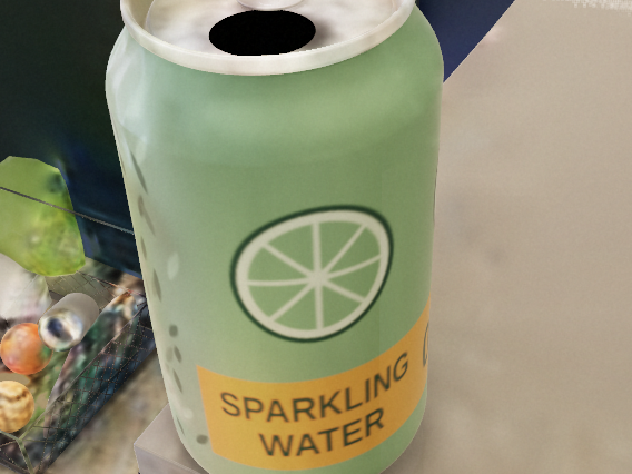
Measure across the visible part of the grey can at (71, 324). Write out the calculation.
Real span ≈ 6.2 cm
Edges: (52, 306), (83, 336)
Apparent span = √((83 − 52)² + (336 − 306)²) = 43 px
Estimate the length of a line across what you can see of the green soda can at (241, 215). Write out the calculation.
Real span ≈ 6.1 cm
Edges: (131, 215), (435, 215)
Apparent span = 435 − 131 = 304 px
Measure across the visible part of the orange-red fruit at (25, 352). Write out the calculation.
Real span ≈ 7.4 cm
Edges: (10, 328), (37, 371)
Apparent span = √((37 − 10)² + (371 − 328)²) = 51 px
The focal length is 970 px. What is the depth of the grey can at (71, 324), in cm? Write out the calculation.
Distance = focal length × real span / apparent span = 970 × 6.2 / 43 = 139.9 cm
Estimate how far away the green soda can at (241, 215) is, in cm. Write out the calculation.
Distance = focal length × real span / apparent span = 970 × 6.1 / 304 = 19.5 cm
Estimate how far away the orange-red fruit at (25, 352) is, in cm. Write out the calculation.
Distance = focal length × real span / apparent span = 970 × 7.4 / 51 = 140.7 cm
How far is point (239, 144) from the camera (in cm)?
16.5
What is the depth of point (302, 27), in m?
0.219
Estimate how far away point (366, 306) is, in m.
0.195
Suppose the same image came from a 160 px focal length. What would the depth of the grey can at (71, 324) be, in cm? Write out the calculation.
Distance = focal length × real span / apparent span = 160 × 6.2 / 43 = 23.1 cm
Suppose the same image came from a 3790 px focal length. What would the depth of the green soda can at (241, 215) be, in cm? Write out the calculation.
Distance = focal length × real span / apparent span = 3790 × 6.1 / 304 = 76.0 cm
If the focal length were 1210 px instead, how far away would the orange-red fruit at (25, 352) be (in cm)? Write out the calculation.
Distance = focal length × real span / apparent span = 1210 × 7.4 / 51 = 175.6 cm
